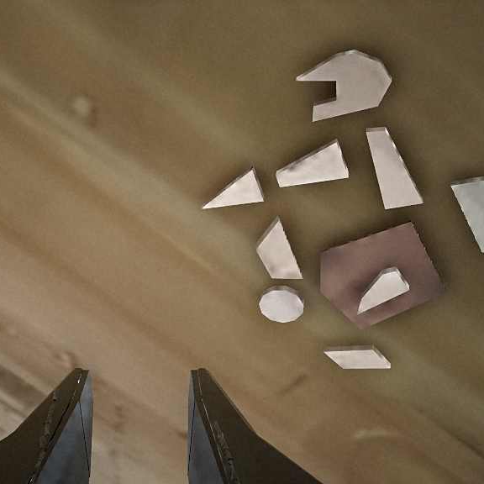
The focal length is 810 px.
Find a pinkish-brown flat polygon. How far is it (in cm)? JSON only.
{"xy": [389, 251], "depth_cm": 16.8}
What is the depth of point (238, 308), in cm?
18.9
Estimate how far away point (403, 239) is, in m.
0.166
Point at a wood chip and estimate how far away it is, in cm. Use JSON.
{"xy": [383, 151], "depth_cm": 15.6}
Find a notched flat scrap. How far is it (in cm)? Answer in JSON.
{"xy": [355, 81], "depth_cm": 15.0}
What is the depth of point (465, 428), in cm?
19.4
